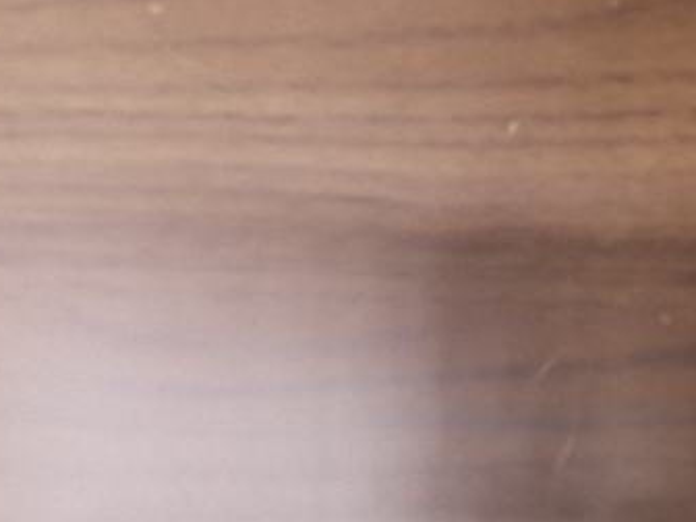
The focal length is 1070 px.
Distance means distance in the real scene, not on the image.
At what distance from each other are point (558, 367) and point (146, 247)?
0.260 ft

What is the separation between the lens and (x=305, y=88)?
200 millimetres

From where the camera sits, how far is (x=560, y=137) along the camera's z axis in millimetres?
195

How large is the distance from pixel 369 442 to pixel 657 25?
0.093m

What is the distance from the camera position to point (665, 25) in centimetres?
19.2

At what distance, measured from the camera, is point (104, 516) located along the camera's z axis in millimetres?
204

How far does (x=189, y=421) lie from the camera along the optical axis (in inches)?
7.97

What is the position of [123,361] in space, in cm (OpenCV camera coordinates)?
(-4.1, 1.8, 20.4)

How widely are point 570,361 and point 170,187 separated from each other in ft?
0.264

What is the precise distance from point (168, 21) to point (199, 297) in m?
0.051

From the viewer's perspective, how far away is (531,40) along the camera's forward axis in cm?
19.5

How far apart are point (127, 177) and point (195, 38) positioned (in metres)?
0.029

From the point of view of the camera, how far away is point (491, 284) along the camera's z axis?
0.643 feet

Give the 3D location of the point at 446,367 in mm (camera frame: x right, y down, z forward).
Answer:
(18, 20, 197)

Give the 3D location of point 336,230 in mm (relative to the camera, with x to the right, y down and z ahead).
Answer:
(-2, -6, 199)

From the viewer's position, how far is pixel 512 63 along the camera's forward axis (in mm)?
196

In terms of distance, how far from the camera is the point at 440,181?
19.7 cm
